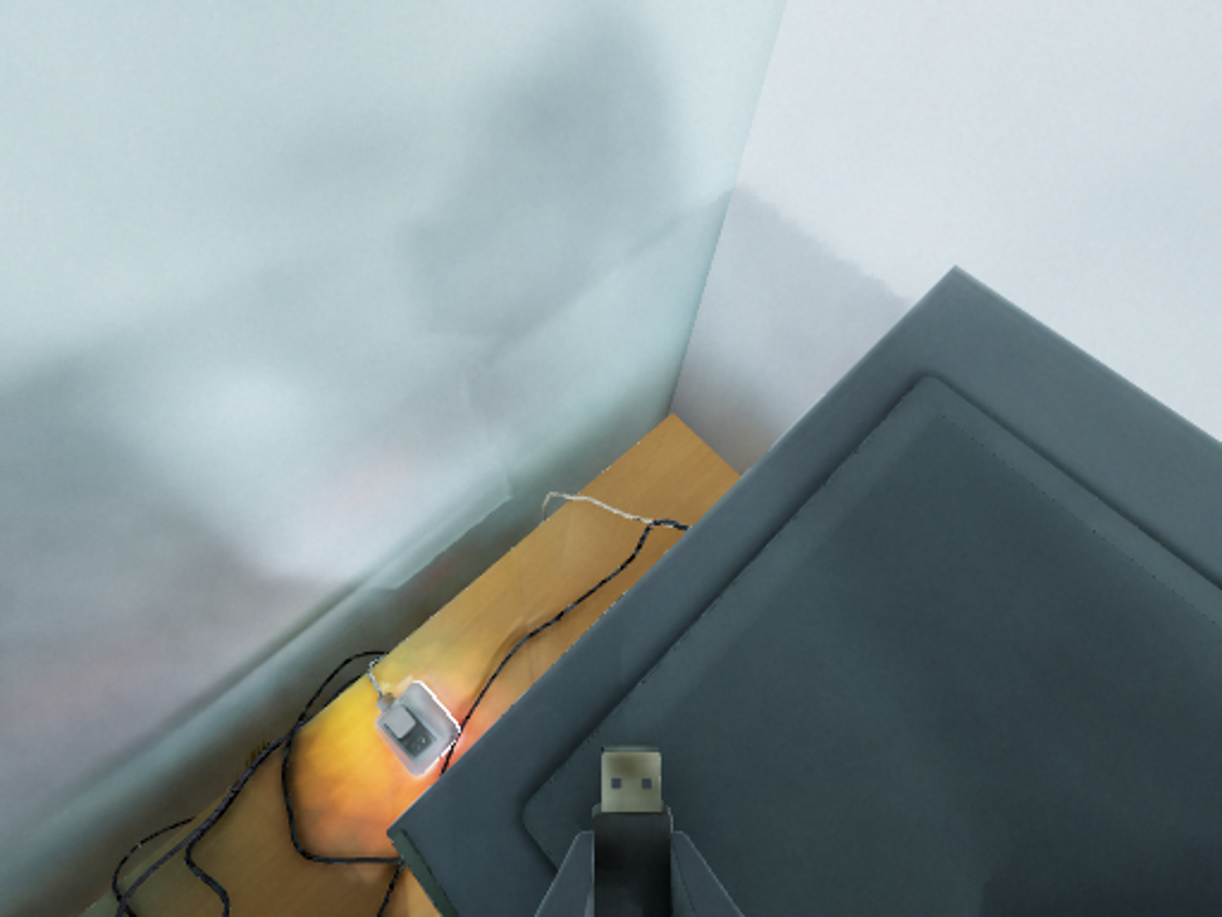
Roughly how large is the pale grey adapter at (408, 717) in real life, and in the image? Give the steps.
Real size ≈ 7.3 cm
Opposite edges: (387, 692), (441, 756)
Size in the image = √((441 - 387)² + (756 - 692)²) = 84 px
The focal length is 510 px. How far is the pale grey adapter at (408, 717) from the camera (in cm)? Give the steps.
Depth = focal length · real size / size in the image = 510 · 7.3 / 84 = 44.3 cm
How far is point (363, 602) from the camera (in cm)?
55.5
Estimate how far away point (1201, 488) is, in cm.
17.7
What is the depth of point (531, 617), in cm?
50.9
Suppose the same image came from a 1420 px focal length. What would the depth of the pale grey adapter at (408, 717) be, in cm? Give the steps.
Depth = focal length · real size / size in the image = 1420 · 7.3 / 84 = 123.4 cm
